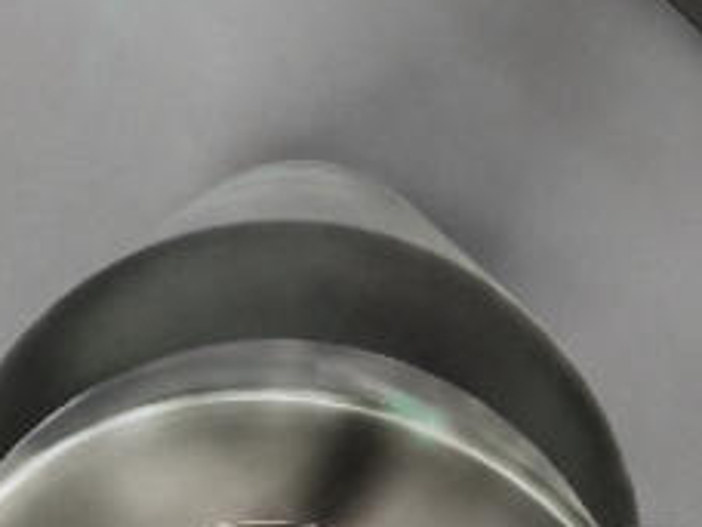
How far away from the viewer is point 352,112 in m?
0.370

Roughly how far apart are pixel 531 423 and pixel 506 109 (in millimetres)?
233

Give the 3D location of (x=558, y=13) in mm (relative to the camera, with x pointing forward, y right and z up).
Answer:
(371, 49, 58)

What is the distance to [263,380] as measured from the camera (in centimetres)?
10.3

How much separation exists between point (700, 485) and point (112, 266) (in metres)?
0.256

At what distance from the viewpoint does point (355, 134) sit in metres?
0.370

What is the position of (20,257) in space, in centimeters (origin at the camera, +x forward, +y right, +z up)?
(36.9, -7.8, 0.1)

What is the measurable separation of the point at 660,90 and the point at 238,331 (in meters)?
0.250

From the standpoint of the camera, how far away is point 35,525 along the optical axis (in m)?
0.101

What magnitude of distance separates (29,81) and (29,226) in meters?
0.034

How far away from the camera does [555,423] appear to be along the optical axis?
0.482ft

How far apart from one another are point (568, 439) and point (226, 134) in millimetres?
232

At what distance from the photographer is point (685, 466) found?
1.243 feet

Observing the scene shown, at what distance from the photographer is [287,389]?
0.102 metres

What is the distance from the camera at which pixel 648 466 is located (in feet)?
1.242

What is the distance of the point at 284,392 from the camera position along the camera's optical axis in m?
0.102

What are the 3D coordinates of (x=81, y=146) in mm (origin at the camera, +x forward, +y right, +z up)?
(367, -63, 27)
